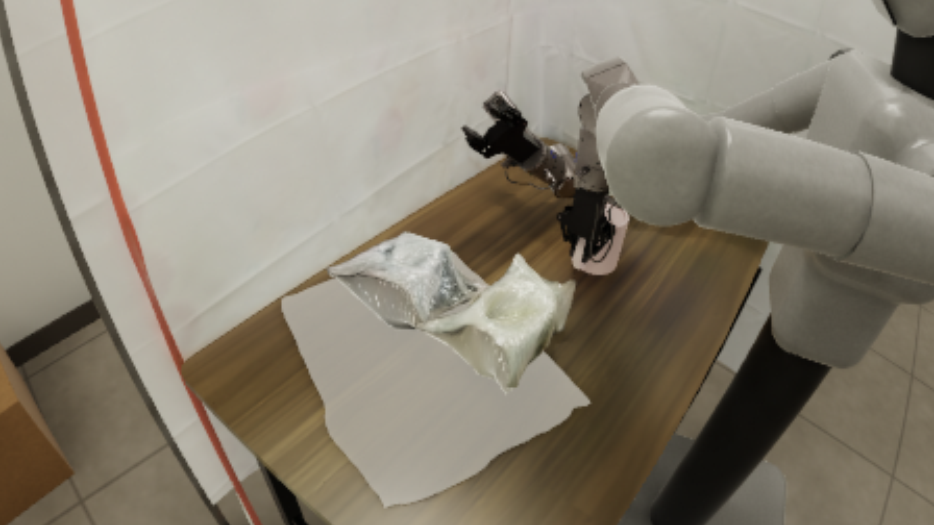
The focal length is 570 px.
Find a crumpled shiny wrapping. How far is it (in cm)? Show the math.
Position in the image: (511, 311)
Opposite edges: (462, 359), (534, 270)
Apparent size = √((534 - 462)² + (359 - 270)²) = 114 px
True size ≈ 15.7 cm
Distance from the camera = focal length × true size / apparent size = 570 × 15.7 / 114 = 78.5 cm
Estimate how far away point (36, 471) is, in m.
1.24
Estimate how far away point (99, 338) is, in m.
1.76
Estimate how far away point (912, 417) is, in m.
1.58
